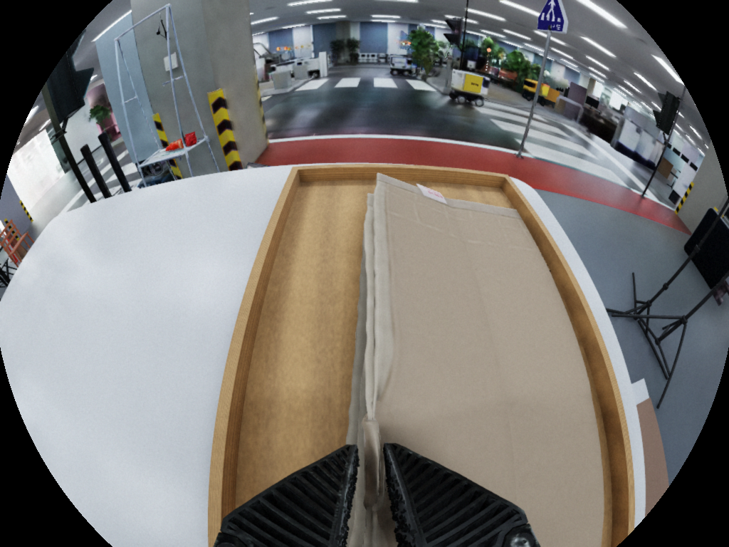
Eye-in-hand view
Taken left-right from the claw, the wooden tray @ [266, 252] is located 3 inches left.
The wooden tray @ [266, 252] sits 7 inches from the camera.
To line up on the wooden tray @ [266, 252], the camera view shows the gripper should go up.
